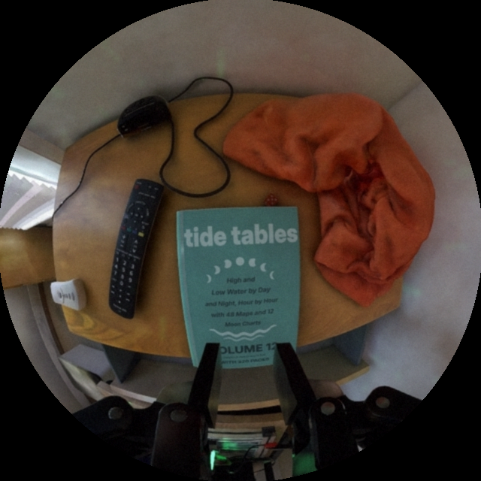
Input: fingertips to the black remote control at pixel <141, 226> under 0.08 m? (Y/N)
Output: N
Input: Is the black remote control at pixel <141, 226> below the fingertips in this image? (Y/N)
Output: N
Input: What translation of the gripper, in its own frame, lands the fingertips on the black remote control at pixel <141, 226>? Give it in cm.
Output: 13.9 cm to the left / 7.0 cm up / 13.5 cm forward
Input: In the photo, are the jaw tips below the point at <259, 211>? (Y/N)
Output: Y
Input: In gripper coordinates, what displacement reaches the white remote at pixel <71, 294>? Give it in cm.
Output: 32.0 cm to the left / 4.9 cm down / 11.1 cm forward
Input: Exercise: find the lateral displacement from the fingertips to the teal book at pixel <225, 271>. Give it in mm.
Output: 22 mm to the left
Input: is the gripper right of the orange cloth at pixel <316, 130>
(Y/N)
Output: N
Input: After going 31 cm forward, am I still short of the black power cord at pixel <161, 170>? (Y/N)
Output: N
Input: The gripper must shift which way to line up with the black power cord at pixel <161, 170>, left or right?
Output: left
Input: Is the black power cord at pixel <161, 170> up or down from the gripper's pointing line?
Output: up
